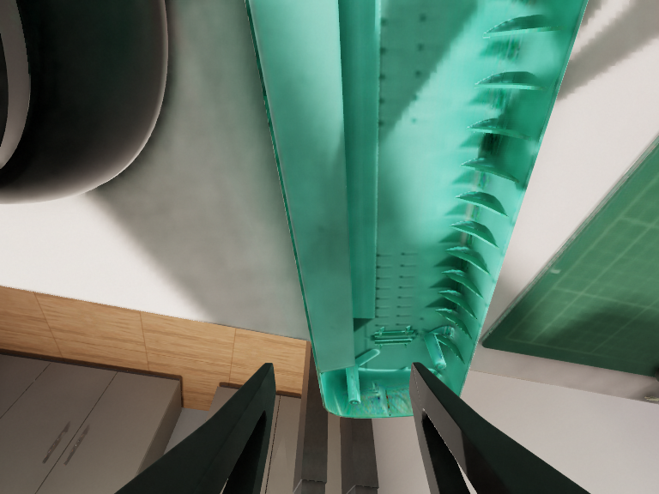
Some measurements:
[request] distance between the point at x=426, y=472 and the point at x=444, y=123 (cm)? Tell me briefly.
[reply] Around 12.8 cm, point to point.
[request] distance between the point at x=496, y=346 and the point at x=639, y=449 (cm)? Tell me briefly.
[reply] Around 91.5 cm, point to point.
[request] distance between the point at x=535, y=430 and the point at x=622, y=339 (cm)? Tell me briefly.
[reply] Around 105.9 cm, point to point.
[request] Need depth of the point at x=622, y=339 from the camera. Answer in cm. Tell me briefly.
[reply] Approximately 20.1 cm.
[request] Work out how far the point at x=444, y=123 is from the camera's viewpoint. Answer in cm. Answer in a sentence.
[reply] I'd say 12.1 cm.
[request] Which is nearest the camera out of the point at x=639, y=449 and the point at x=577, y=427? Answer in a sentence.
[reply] The point at x=639, y=449 sits closer.
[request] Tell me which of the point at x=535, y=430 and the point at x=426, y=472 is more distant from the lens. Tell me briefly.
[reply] The point at x=535, y=430, by depth.
